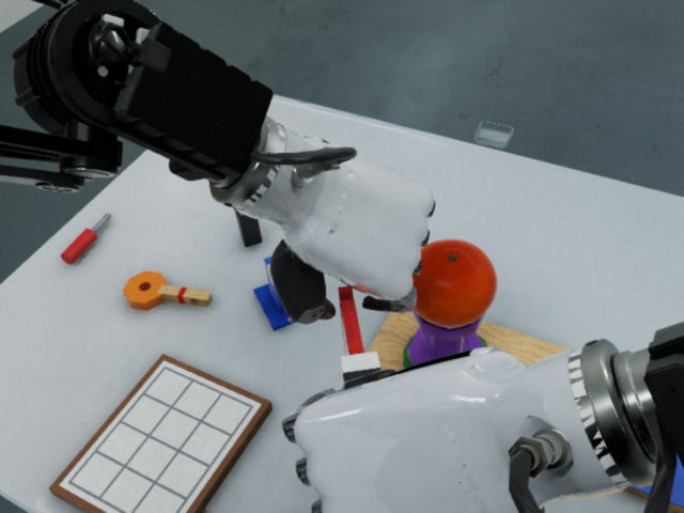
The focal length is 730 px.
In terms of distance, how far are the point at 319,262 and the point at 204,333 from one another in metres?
0.31

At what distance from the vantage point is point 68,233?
826mm

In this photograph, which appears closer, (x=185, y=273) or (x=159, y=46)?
(x=159, y=46)

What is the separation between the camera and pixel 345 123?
3.079ft

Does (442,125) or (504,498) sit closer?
(504,498)

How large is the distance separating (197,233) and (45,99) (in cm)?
47.6

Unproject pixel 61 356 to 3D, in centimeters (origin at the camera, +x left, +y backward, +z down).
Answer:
(27.0, -70.3, 9.6)

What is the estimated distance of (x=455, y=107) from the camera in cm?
212.0

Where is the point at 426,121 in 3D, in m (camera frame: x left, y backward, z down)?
(-0.242, -2.082, -0.385)

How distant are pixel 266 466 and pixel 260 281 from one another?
0.690 ft

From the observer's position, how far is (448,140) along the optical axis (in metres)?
0.90

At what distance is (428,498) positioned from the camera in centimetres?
29.6

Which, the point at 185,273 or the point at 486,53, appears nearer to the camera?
the point at 185,273

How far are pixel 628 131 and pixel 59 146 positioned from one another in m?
1.91

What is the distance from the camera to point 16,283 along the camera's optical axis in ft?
2.55

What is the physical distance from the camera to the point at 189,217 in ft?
2.73

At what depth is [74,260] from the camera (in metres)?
0.78
